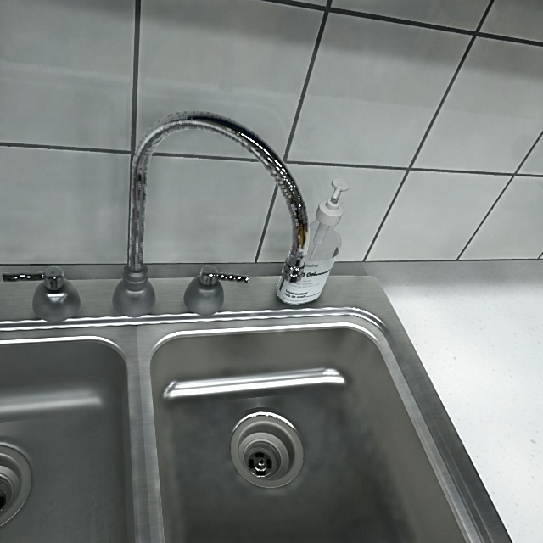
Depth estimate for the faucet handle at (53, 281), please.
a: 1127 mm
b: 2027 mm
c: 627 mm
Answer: c: 627 mm
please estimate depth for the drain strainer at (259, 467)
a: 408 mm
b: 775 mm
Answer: b: 775 mm
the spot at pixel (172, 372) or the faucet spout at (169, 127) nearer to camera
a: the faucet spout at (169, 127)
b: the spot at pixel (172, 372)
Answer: a: the faucet spout at (169, 127)
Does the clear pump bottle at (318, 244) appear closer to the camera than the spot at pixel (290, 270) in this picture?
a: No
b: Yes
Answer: a: No
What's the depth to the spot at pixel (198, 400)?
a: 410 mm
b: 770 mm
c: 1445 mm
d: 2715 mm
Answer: b: 770 mm
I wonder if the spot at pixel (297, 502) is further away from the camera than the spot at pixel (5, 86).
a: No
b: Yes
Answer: b: Yes
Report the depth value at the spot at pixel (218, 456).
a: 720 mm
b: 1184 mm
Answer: a: 720 mm
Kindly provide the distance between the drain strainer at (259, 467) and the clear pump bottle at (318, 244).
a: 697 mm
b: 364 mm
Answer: b: 364 mm
